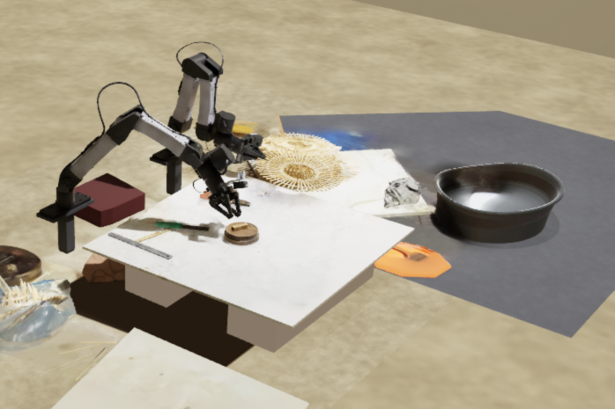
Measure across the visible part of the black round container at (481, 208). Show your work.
Real size ≈ 43.9 cm
Opposite edges: (436, 206), (560, 199)
Apparent size = √((560 - 436)² + (206 - 199)²) = 124 px
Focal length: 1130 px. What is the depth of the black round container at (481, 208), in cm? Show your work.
Depth = focal length × real size / apparent size = 1130 × 43.9 / 124 = 400.1 cm
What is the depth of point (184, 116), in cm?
423.1
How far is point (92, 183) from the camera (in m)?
4.358
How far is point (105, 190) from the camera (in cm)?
430.7
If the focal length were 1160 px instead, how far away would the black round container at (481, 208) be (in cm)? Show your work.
Depth = focal length × real size / apparent size = 1160 × 43.9 / 124 = 410.7 cm
